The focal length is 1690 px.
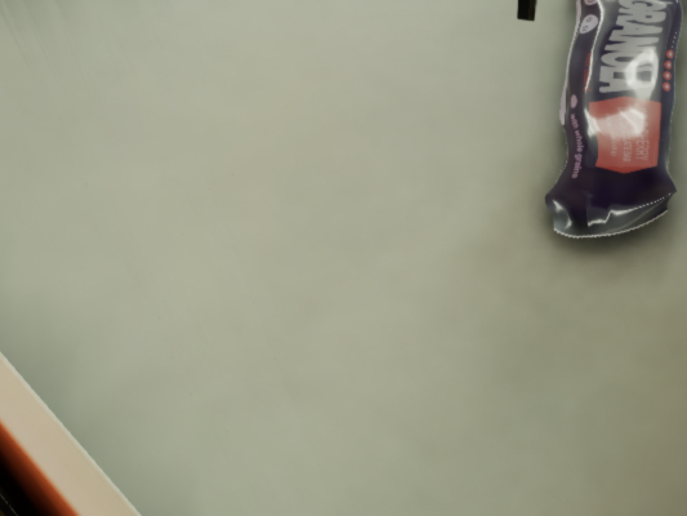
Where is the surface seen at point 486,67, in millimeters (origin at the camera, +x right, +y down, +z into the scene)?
(61, -81, 721)

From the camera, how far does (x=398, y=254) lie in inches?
26.33

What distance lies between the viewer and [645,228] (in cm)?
67.0

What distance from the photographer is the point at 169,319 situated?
25.86 inches

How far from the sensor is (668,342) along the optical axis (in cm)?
64.0

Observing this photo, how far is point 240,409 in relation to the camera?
0.633m

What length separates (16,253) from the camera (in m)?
0.678

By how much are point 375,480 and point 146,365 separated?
10.1 centimetres

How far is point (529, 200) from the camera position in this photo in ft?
2.233

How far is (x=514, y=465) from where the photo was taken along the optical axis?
61.5 cm

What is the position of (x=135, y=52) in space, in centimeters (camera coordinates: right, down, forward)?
(-9.0, -8.9, 73.5)

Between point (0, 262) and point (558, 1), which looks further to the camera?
point (558, 1)

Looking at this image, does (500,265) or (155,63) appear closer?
(500,265)

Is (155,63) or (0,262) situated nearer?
(0,262)

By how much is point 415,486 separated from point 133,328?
12.8 cm

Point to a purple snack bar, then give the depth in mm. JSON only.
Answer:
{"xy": [638, 182], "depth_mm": 666}

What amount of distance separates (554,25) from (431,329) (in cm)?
16.3

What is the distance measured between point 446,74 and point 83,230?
6.58 inches
